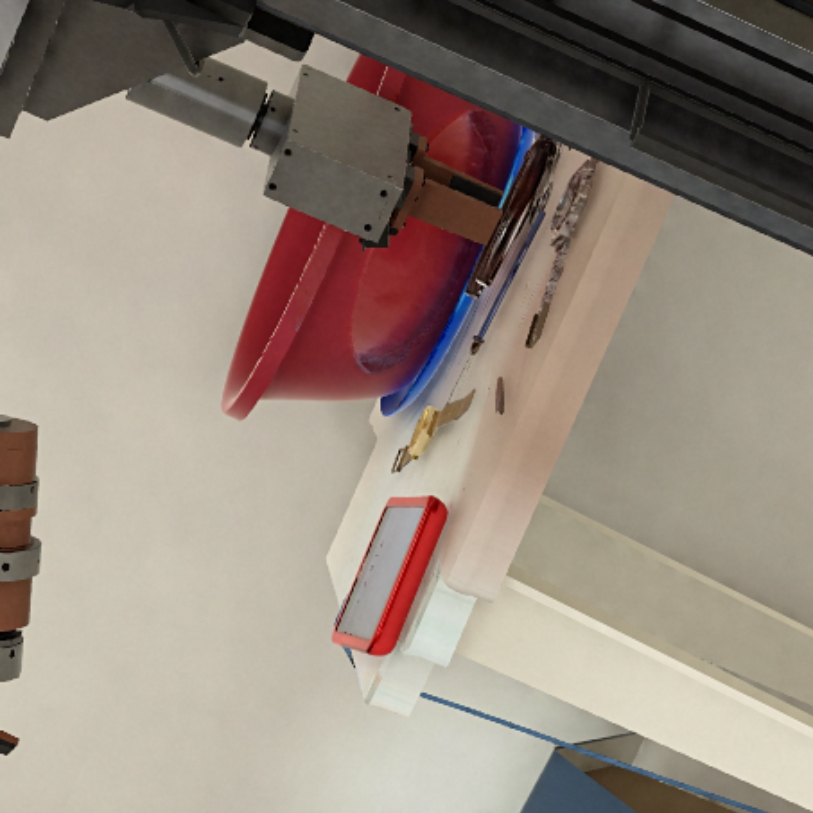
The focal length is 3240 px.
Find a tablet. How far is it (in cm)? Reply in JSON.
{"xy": [375, 625], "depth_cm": 212.3}
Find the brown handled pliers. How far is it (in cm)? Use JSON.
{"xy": [478, 279], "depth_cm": 226.2}
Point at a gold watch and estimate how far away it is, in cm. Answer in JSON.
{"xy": [426, 433], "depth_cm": 230.5}
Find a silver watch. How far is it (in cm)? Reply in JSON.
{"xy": [562, 219], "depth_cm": 209.0}
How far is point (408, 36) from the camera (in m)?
1.432
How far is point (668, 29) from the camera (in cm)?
141.6
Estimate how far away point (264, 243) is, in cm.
267.7
